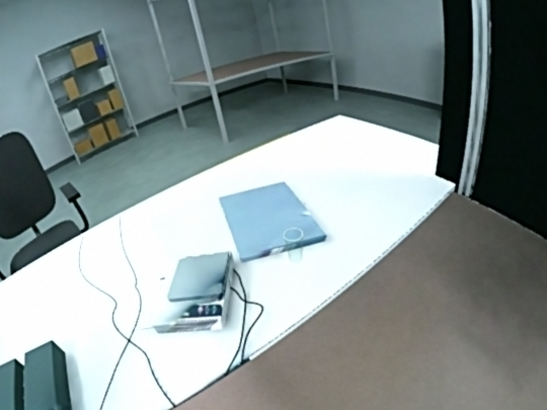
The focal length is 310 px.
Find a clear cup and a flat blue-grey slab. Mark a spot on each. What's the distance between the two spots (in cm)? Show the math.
Clear cup: pixel (297, 247), depth ≈ 65.8 cm
Flat blue-grey slab: pixel (254, 226), depth ≈ 80.3 cm
Offset in the image plane ≈ 10.0 cm
Depth offset = 80.3 − 65.8 = 14.5 cm
Distance = √(offset in the image plane² + depth offset²) = √(10.0² + 14.5²) = 17.6 cm
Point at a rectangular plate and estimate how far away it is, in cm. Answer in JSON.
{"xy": [208, 267], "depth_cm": 66.7}
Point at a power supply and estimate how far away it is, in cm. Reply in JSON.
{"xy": [51, 387], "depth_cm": 47.4}
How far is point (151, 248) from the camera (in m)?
0.85
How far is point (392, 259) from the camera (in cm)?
63.2
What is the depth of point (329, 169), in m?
0.99
